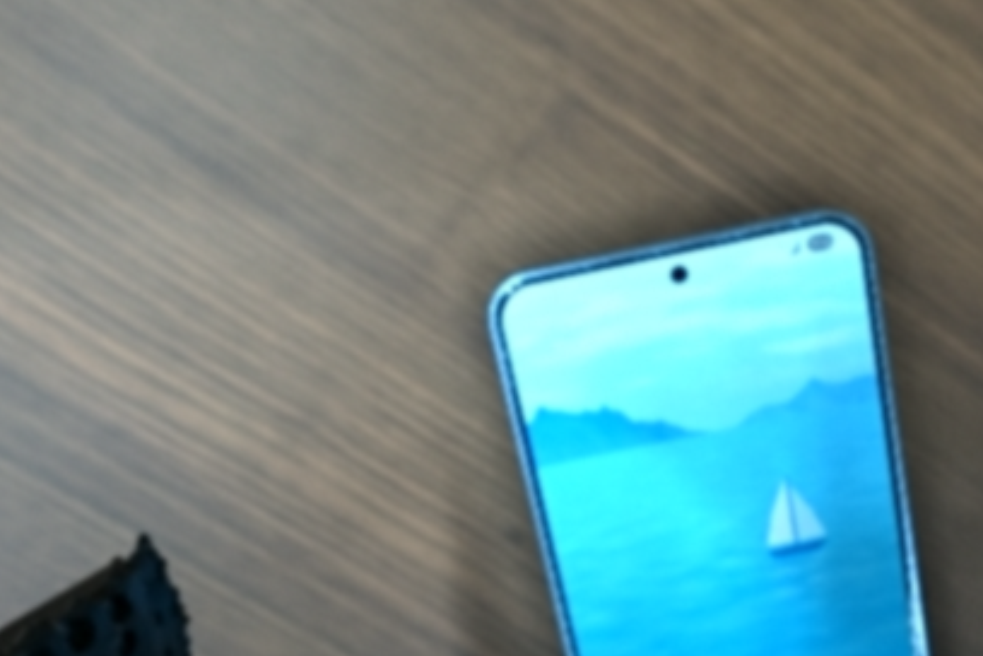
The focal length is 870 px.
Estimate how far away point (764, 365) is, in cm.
16.0
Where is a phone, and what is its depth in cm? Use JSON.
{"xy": [731, 435], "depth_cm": 16.3}
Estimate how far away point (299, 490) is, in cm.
16.9
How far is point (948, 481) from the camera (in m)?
0.177
